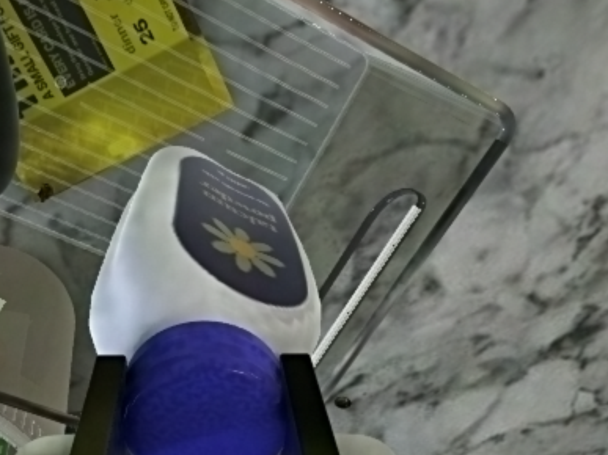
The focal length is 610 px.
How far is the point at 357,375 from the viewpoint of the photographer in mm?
366

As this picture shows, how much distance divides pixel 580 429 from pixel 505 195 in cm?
17.8

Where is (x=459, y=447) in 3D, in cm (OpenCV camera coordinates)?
(9.7, 14.3, 40.3)

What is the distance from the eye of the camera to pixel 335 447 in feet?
0.38

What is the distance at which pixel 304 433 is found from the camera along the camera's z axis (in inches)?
4.72

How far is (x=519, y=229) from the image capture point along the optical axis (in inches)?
13.62

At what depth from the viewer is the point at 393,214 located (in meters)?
0.33

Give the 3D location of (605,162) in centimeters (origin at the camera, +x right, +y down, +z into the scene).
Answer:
(14.5, -2.9, 33.9)

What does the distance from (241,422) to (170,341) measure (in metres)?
0.02

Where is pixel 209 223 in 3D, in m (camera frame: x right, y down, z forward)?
(-0.028, -0.001, 0.179)

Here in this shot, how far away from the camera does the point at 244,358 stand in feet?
0.43

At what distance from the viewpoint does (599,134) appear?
33.2cm

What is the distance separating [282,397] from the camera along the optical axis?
0.13 meters

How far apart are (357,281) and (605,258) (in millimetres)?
133

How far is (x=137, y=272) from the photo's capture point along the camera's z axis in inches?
5.94
